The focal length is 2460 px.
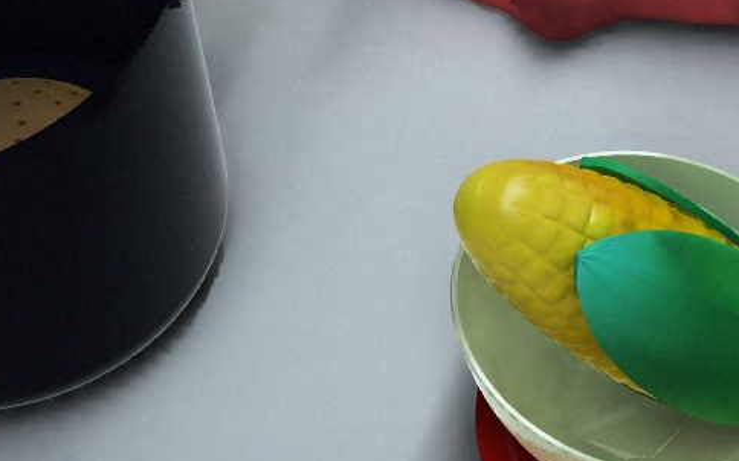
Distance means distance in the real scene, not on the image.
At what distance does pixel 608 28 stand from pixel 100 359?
6.11 inches

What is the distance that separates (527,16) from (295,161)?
0.07 m

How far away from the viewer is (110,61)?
592mm

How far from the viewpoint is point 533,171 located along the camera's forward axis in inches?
18.35

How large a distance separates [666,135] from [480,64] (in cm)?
5.1

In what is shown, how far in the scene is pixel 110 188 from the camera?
499mm

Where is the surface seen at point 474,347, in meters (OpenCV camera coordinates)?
(0.021, 0.023, 0.492)

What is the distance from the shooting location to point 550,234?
46.1cm

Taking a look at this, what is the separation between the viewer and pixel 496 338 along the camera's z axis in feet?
1.67

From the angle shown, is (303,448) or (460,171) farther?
(460,171)

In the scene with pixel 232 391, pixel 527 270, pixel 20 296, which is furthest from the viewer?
pixel 232 391

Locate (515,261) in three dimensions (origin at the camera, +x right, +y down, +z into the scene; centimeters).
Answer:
(2.7, 0.6, 46.3)

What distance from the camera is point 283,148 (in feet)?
1.92

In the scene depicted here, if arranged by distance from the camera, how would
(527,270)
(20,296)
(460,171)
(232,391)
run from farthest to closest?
(460,171) > (232,391) > (20,296) > (527,270)

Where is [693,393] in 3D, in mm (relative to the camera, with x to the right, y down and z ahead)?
(63, 32, 480)

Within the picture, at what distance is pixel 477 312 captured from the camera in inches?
19.69

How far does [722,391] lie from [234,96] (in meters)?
0.17

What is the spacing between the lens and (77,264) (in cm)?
50.6

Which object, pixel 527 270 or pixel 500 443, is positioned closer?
pixel 527 270

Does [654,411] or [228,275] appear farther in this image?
[228,275]

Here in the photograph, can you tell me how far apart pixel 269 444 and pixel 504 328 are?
0.06 metres

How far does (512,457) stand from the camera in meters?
0.51

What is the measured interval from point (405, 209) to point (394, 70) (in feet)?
0.15
